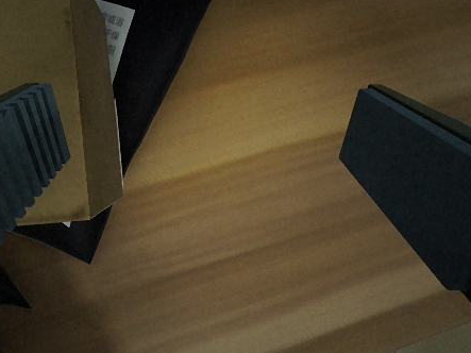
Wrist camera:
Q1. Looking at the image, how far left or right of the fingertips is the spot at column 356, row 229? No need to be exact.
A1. Laterally, the spot at column 356, row 229 lies away from the gripper tips by 6 inches to the right.

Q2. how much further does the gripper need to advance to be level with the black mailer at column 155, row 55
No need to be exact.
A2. The gripper's remaining advance to be level with the black mailer at column 155, row 55 is 5 inches.

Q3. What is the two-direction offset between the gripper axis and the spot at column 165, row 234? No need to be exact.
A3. In the plane at right angles to the fingers, the tool must move to align with the spot at column 165, row 234 by 1 inch to the left and 6 inches down.

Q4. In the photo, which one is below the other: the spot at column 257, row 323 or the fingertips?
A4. The spot at column 257, row 323 appears below the fingertips in the photo.

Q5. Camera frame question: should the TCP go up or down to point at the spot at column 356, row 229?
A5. Pointing the TCP at the spot at column 356, row 229 means moving it in the image down.

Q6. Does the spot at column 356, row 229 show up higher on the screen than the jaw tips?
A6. No.

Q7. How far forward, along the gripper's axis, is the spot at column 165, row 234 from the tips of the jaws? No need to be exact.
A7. Along the tool axis, the spot at column 165, row 234 sits beyond the tool tip by 4 inches.

